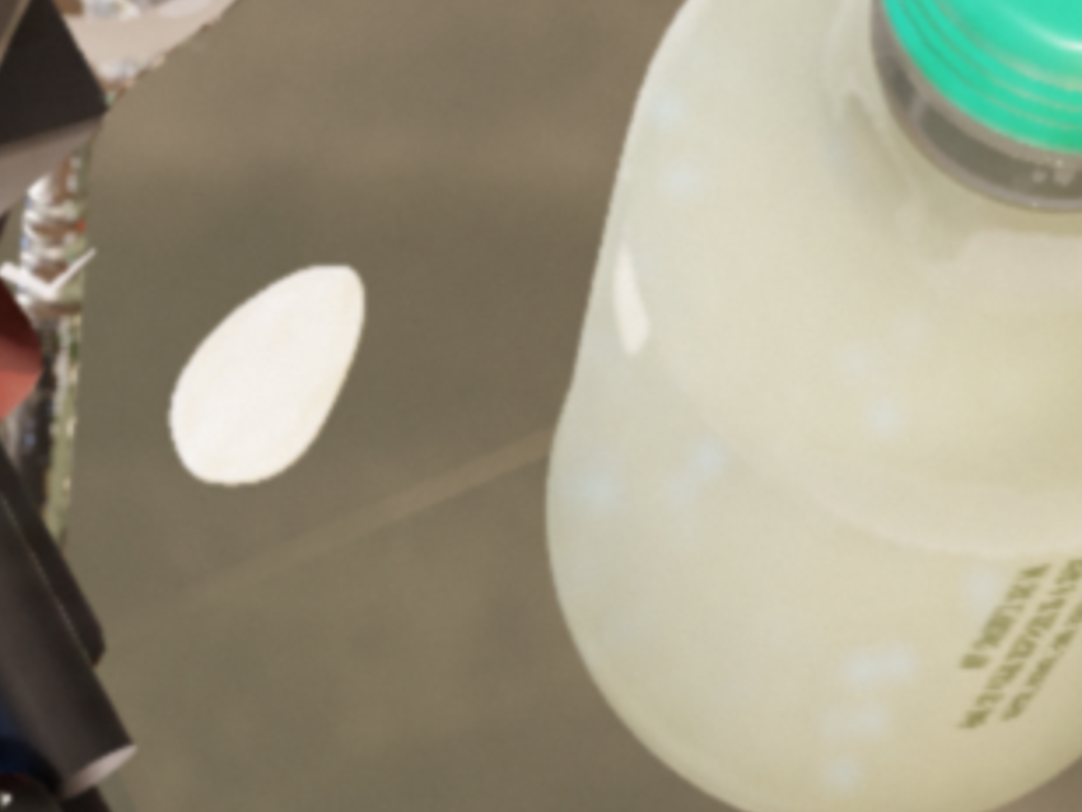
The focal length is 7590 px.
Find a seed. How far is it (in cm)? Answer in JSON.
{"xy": [306, 327], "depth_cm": 59.2}
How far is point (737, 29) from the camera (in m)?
0.488
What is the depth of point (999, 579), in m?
0.498
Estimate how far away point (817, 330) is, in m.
0.481
